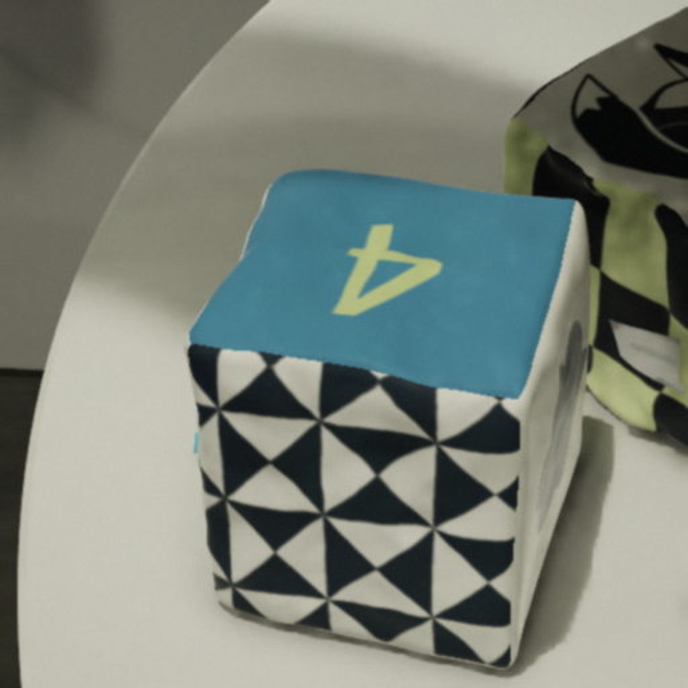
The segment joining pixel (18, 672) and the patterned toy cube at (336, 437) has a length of 1.06 metres.
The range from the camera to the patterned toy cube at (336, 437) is 0.42 metres.
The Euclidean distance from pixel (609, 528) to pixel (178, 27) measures 1.03 metres.
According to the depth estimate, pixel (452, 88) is 0.65 metres from the camera.
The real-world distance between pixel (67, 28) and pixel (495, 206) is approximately 1.06 metres.
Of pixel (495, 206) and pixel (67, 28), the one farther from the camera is pixel (67, 28).
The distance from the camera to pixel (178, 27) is 1.46 metres.
